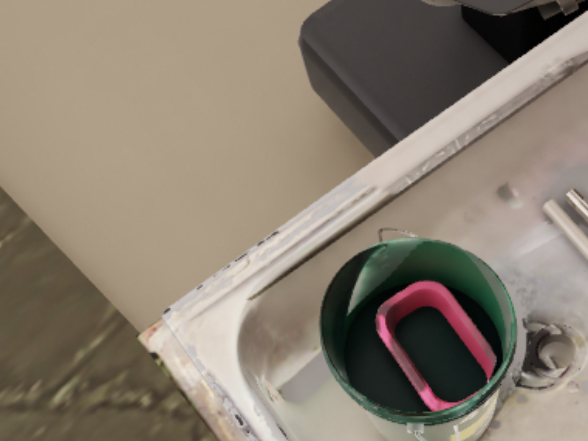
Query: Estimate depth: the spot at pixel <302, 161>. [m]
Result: 2.061
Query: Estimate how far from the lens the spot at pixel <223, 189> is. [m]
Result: 2.062
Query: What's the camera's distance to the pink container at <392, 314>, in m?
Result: 1.095
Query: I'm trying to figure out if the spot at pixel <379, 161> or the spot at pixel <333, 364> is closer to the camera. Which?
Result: spot at pixel <333, 364>
